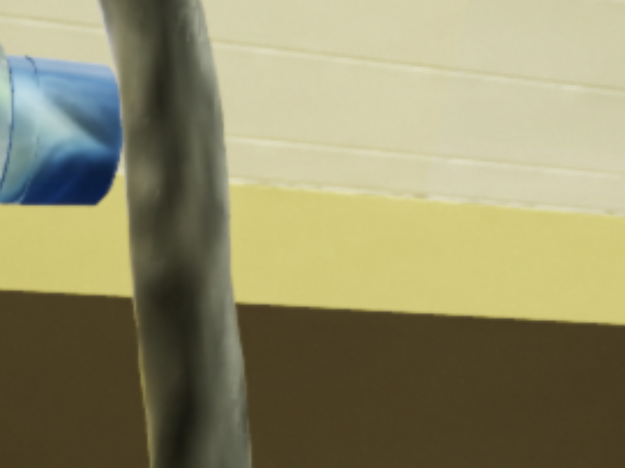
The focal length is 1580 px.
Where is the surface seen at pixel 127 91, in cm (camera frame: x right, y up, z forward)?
(-2.4, 1.8, 20.1)

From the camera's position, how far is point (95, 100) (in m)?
0.296

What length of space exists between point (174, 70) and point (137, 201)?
17 mm

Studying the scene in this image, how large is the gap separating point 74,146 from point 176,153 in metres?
0.097

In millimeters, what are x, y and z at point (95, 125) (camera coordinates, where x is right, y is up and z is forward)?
(-41, 20, 295)

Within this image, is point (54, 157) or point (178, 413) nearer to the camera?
point (178, 413)

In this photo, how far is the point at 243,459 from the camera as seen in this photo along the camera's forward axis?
0.663 ft

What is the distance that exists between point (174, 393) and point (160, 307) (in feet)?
0.036

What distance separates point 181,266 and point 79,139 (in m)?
0.100

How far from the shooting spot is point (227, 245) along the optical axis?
0.663 feet

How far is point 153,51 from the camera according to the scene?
0.200 metres

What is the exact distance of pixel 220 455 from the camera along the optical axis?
0.199 meters

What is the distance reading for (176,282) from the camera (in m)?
0.199

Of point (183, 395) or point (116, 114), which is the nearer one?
point (183, 395)

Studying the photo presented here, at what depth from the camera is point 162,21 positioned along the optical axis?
20.0cm

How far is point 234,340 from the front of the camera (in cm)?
20.4

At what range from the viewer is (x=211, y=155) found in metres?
0.202

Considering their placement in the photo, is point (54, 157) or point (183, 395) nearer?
point (183, 395)

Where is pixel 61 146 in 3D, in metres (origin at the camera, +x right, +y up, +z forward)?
(-0.047, 0.016, 0.292)

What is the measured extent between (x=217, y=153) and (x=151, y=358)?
2.8 centimetres
